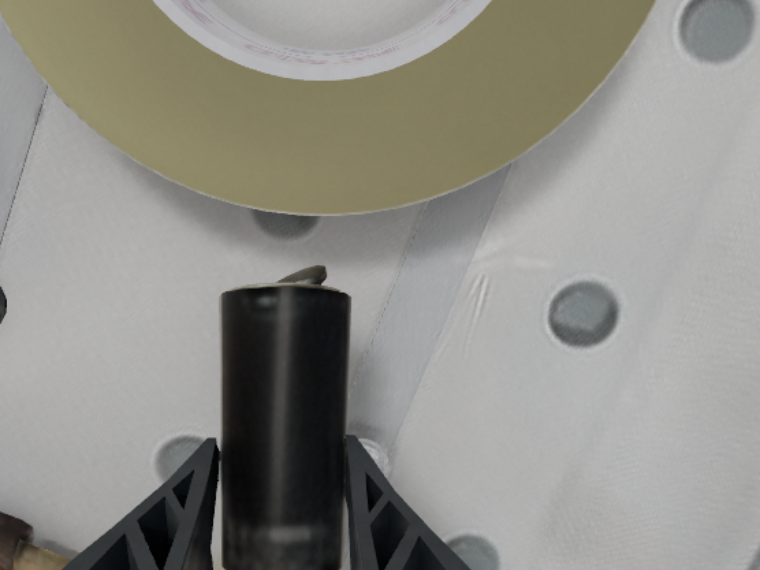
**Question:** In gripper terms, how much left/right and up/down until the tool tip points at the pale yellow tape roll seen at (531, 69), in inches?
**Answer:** right 1.8, up 1.9

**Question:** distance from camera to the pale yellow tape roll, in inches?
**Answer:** 7.2

